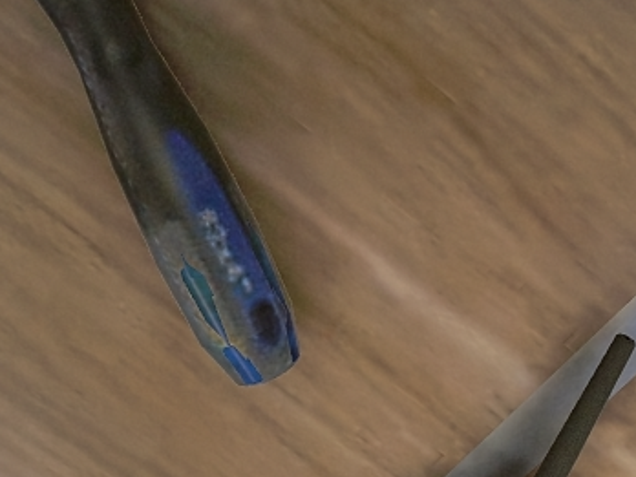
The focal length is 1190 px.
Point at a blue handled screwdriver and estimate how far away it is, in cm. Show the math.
Pixel: (220, 296)
Edge pixels: (112, 169), (204, 124)
Size in pixels = sqrt((204 - 112)^2 + (169 - 124)^2) = 102 px
Actual size: about 2.5 cm
Distance from the camera = focal length * actual size / size in pixels = 1190 * 2.5 / 102 = 29.2 cm
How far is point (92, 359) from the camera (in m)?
0.338
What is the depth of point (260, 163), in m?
0.314
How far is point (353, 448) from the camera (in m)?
0.352
